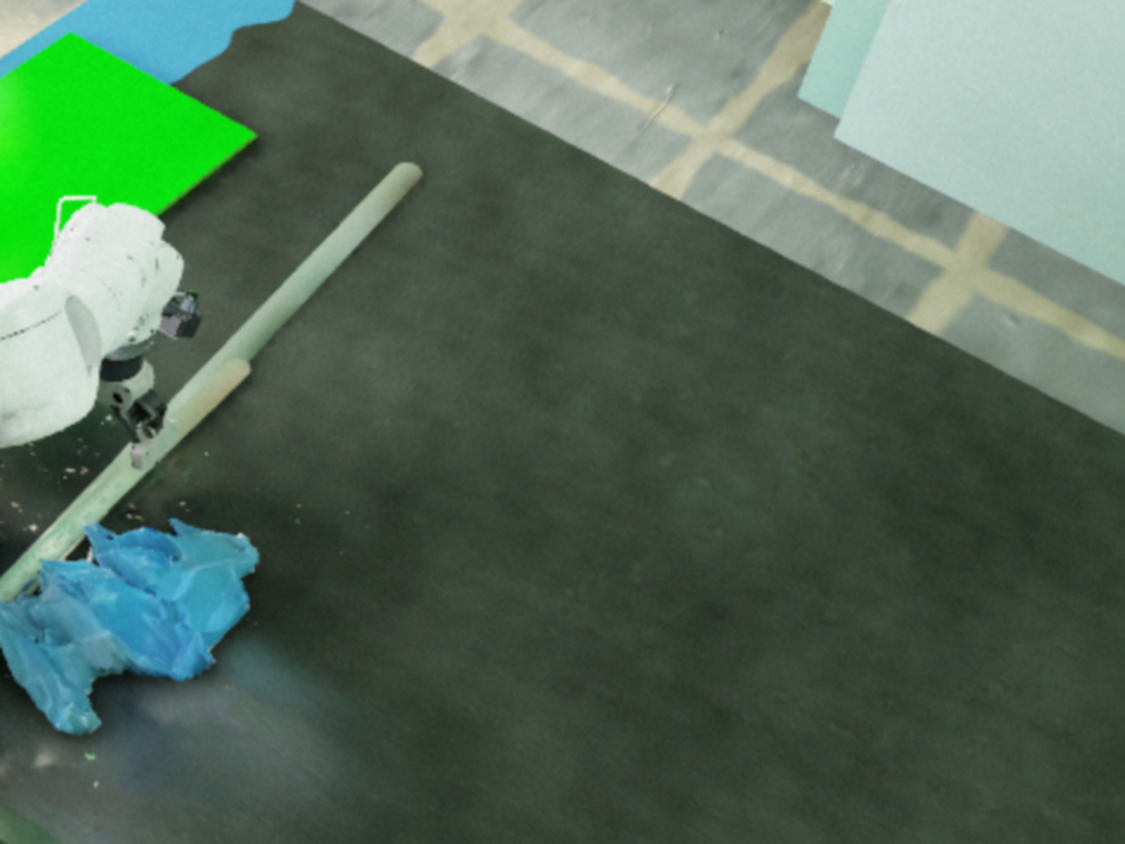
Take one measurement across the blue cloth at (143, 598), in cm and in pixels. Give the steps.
Real span ≈ 28.5 cm
Edge pixels: (9, 668), (249, 543)
Span in pixels = √((249 − 9)² + (668 − 543)²) = 271 px
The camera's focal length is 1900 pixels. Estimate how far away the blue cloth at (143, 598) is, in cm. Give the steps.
Depth = focal length × real span / span in pixels = 1900 × 28.5 / 271 = 199.8 cm
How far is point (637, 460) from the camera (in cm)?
217.5
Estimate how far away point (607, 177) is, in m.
2.51
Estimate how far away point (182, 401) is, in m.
2.11
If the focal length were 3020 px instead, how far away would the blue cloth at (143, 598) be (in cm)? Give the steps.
Depth = focal length × real span / span in pixels = 3020 × 28.5 / 271 = 317.6 cm
